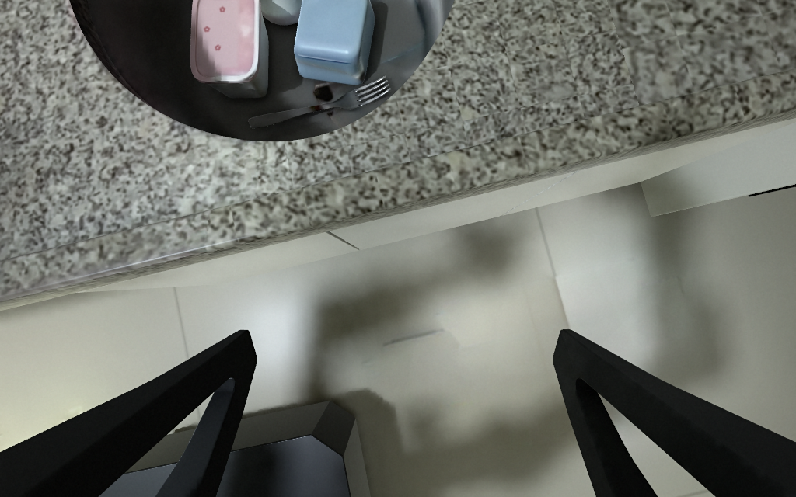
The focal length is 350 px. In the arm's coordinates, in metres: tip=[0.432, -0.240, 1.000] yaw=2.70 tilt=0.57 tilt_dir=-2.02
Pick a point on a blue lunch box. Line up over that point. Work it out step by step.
Blue lunch box: pixel (331, 35)
Going straight down, the gripper lands at: (402, 281)
Error right in the picture ≈ -0.078 m
Error up in the picture ≈ 0.287 m
Picture right, in the arm's axes = (cos(yaw), sin(yaw)) = (cos(2.70), sin(2.70)) = (-0.904, 0.427)
Picture up, in the arm's axes = (-sin(yaw), cos(yaw)) = (-0.427, -0.904)
Move = error right * picture right + error up * picture up = -0.078 * (-0.904, 0.427) + 0.287 * (-0.427, -0.904) = (-0.052, -0.293) m
Goal = tip + move = (0.432, -0.240) + (-0.052, -0.293) = (0.380, -0.533) m
Length of the move = sqrt((-0.052)^2 + (-0.293)^2) = 0.298 m
Lined up before moving (within 0.02 m)? 0.298 >= 0.02, so no
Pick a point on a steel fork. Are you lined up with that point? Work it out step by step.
Steel fork: pixel (256, 122)
Going straight down, the gripper lands at: (402, 281)
Error right in the picture ≈ -0.164 m
Error up in the picture ≈ 0.193 m
Picture right, in the arm's axes = (cos(yaw), sin(yaw)) = (cos(2.70), sin(2.70)) = (-0.904, 0.427)
Picture up, in the arm's axes = (-sin(yaw), cos(yaw)) = (-0.427, -0.904)
Move = error right * picture right + error up * picture up = -0.164 * (-0.904, 0.427) + 0.193 * (-0.427, -0.904) = (0.066, -0.245) m
Goal = tip + move = (0.432, -0.240) + (0.066, -0.245) = (0.498, -0.485) m
Length of the move = sqrt(0.066^2 + (-0.245)^2) = 0.254 m
Lined up (within 0.02 m)? 0.254 >= 0.02, so no
